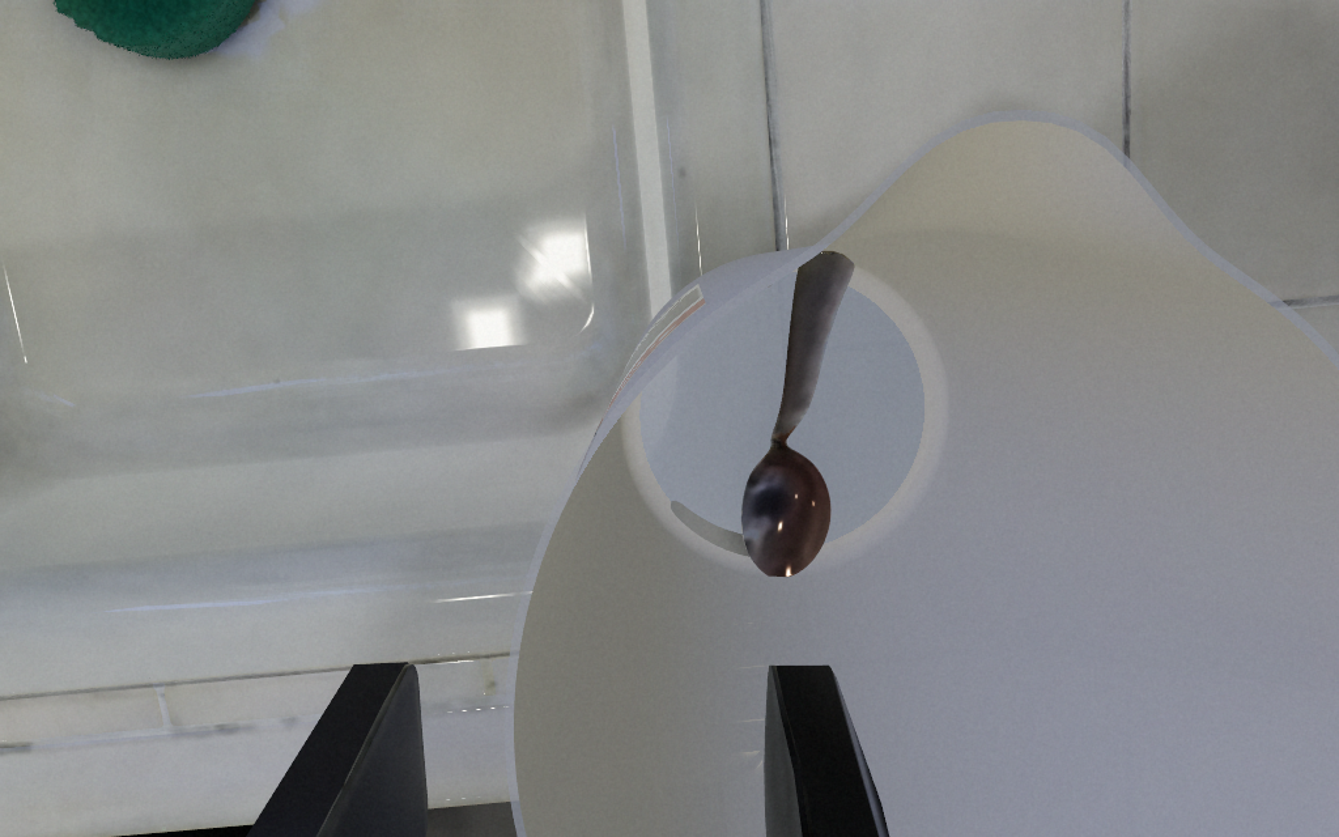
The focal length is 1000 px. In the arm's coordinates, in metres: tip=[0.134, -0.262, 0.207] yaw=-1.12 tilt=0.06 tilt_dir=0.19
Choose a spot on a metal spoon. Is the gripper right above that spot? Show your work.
Metal spoon: pixel (795, 502)
Where the gripper would land: (635, 381)
Error right in the image ≈ 0.053 m
Error up in the image ≈ -0.040 m
Image right, in the arm's axes = (cos(yaw), sin(yaw)) = (cos(-1.12), sin(-1.12)) = (0.436, -0.900)
Image up, in the arm's axes = (-sin(yaw), cos(yaw)) = (0.900, 0.436)
Move = error right * image right + error up * image up = 0.053 * (0.436, -0.900) + (-0.040) * (0.900, 0.436) = (-0.013, -0.065) m
Target = tip + move = (0.134, -0.262) + (-0.013, -0.065) = (0.121, -0.327) m
Length of the move = sqrt((-0.013)^2 + (-0.065)^2) = 0.066 m
Lined up (within 0.02 m)? 0.066 >= 0.02, so no
